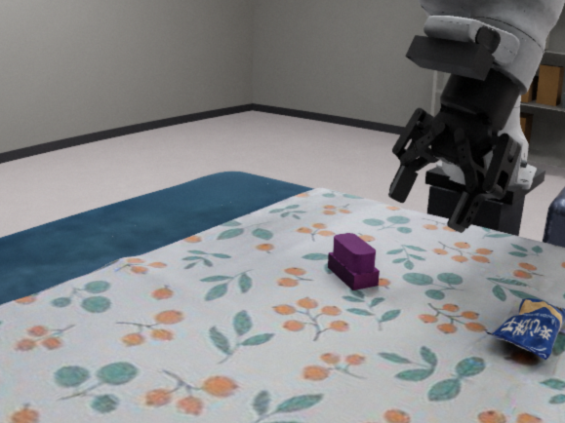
From the lens, pixel (84, 312) is about 20.5 in away.
Between pixel (98, 295) and the blue snack bag at (541, 338), the nearer to the camera turns out to be the blue snack bag at (541, 338).
Weighing pixel (547, 398) against the purple box at (360, 258) for camera distance, the nearer is pixel (547, 398).
Pixel (412, 173) sits 22.7 in from the camera.
